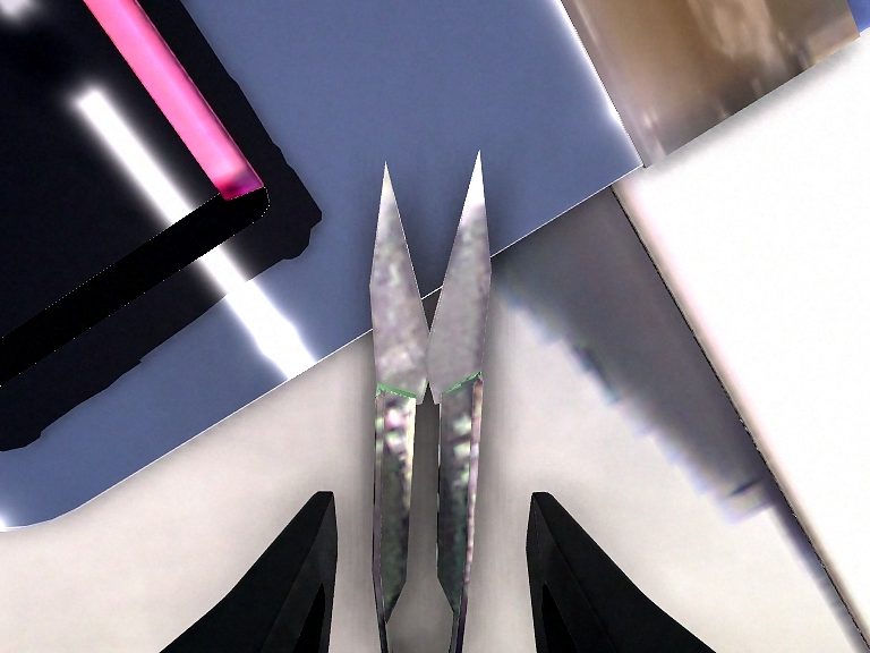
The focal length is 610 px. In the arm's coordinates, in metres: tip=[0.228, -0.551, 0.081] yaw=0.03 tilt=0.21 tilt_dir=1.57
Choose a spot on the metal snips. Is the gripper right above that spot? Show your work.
Metal snips: pixel (394, 277)
Where the gripper would land: (431, 481)
Gap right in the picture ≈ -0.007 m
Gap up in the picture ≈ 0.043 m
Picture right, in the arm's axes = (cos(yaw), sin(yaw)) = (cos(0.03), sin(0.03)) = (1.000, 0.030)
Picture up, in the arm's axes = (-sin(yaw), cos(yaw)) = (-0.030, 1.000)
Move = gap right × picture right + gap up × picture up = -0.007 × (1.000, 0.030) + 0.043 × (-0.030, 1.000) = (-0.008, 0.043) m
Goal = tip + move = (0.228, -0.551) + (-0.008, 0.043) = (0.220, -0.508) m
Length of the move = √((-0.008)² + 0.043²) = 0.044 m
Lined up (within 0.02 m)? 0.044 ≥ 0.02, so no
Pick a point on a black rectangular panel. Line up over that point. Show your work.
Black rectangular panel: pixel (179, 254)
Where the gripper would land: (431, 481)
Gap right in the picture ≈ -0.044 m
Gap up in the picture ≈ 0.046 m
Picture right, in the arm's axes = (cos(yaw), sin(yaw)) = (cos(0.03), sin(0.03)) = (1.000, 0.030)
Picture up, in the arm's axes = (-sin(yaw), cos(yaw)) = (-0.030, 1.000)
Move = gap right × picture right + gap up × picture up = -0.044 × (1.000, 0.030) + 0.046 × (-0.030, 1.000) = (-0.045, 0.045) m
Goal = tip + move = (0.228, -0.551) + (-0.045, 0.045) = (0.183, -0.506) m
Length of the move = √((-0.045)² + 0.045²) = 0.064 m
Already lined up (within 0.02 m)? 0.064 ≥ 0.02, so no
